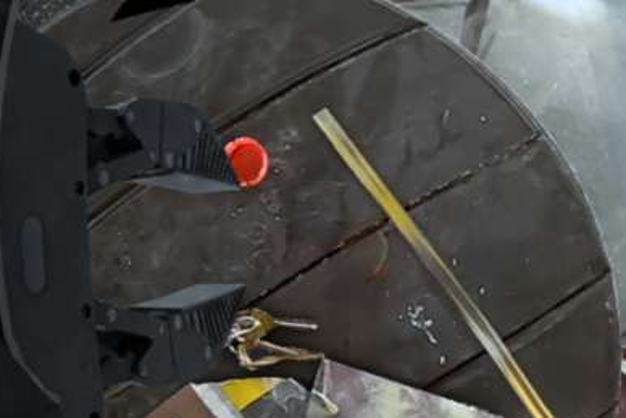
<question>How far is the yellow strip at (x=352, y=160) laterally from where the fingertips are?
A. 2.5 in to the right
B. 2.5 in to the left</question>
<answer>A.</answer>
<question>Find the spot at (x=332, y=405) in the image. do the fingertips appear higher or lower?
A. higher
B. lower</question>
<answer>A.</answer>
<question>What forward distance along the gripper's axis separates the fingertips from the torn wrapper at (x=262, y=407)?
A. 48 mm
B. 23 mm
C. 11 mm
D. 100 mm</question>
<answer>A.</answer>
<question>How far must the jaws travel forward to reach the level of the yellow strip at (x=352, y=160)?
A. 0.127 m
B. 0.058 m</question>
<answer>B.</answer>
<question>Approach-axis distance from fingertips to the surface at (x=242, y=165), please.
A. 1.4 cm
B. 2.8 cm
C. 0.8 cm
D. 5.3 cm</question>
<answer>D.</answer>
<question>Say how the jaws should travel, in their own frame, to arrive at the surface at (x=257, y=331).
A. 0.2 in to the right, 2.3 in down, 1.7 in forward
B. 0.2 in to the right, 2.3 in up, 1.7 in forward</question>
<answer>A.</answer>
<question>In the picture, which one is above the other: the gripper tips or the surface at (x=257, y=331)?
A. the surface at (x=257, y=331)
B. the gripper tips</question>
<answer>B.</answer>
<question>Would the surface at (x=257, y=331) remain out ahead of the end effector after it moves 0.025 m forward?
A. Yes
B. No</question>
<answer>A.</answer>
